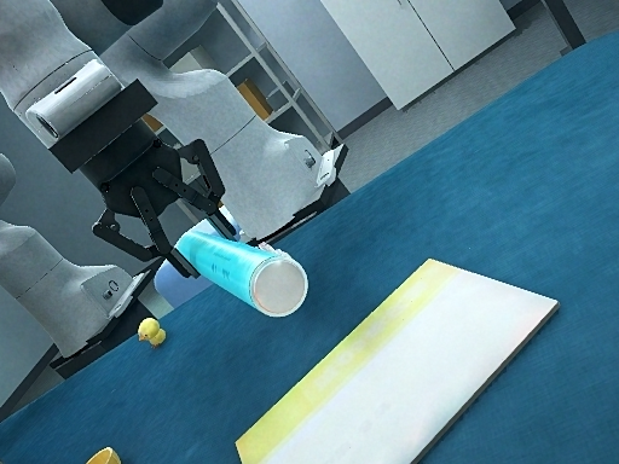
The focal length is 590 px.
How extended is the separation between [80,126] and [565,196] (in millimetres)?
374

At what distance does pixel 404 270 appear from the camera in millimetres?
500

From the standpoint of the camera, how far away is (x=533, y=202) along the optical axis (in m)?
0.450

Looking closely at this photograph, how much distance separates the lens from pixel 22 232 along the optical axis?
3.434 feet

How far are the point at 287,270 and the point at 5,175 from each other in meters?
0.773

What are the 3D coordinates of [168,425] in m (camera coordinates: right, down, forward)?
(-0.135, 0.186, 0.562)

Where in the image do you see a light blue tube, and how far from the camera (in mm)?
(236, 268), 431 mm

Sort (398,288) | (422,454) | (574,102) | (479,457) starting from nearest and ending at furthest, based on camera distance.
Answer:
(479,457) < (422,454) < (398,288) < (574,102)

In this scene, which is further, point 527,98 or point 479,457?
point 527,98

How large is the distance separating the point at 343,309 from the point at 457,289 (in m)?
0.129

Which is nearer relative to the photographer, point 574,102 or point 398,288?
point 398,288

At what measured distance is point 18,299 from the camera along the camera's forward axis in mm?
1052

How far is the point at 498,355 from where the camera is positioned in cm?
33.2

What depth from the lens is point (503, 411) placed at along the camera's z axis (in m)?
0.304

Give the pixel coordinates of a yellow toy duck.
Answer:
(148, 332)

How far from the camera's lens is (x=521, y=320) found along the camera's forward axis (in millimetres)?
343

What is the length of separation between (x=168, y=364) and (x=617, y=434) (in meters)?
0.548

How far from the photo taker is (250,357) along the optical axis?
0.565 metres

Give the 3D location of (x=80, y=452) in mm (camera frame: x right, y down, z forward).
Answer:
(-258, 249, 661)
